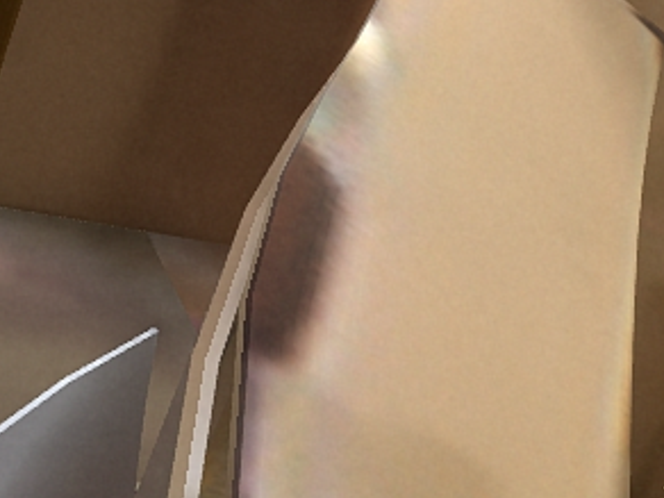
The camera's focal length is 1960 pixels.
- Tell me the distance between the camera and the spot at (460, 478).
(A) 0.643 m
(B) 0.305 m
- (B)
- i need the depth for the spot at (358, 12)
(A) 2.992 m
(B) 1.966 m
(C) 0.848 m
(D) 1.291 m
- (C)
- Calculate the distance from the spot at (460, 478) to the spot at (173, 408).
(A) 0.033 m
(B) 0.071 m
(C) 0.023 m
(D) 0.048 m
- (D)
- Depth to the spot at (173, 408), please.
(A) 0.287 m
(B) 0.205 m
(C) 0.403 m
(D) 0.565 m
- (A)
